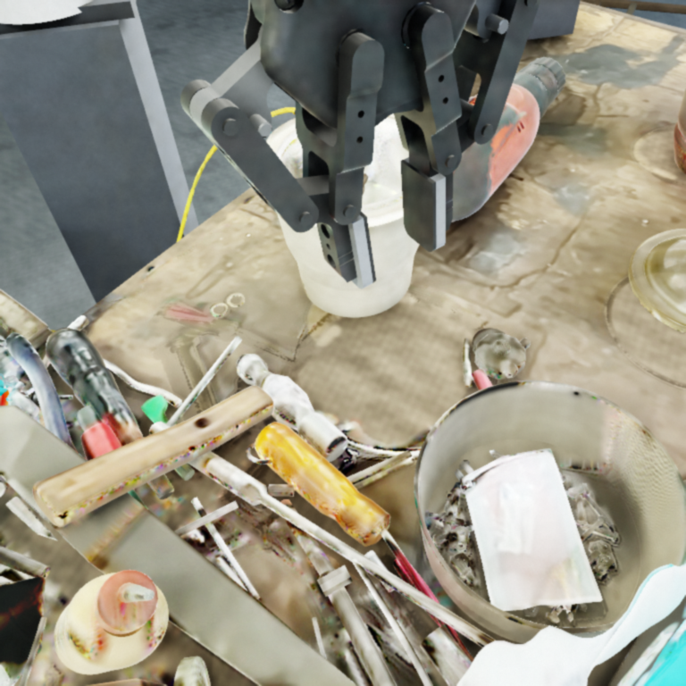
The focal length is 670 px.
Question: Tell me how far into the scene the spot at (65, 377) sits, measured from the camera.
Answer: I'd estimate 17.1 in.

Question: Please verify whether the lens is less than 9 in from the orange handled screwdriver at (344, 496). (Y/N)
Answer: N

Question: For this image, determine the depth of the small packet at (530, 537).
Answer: About 14.6 in.

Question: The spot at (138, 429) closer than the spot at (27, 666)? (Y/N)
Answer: N

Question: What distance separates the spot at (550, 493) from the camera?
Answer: 15.1 in, roughly.

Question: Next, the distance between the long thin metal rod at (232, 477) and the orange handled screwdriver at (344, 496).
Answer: Around 2.5 in, point to point.

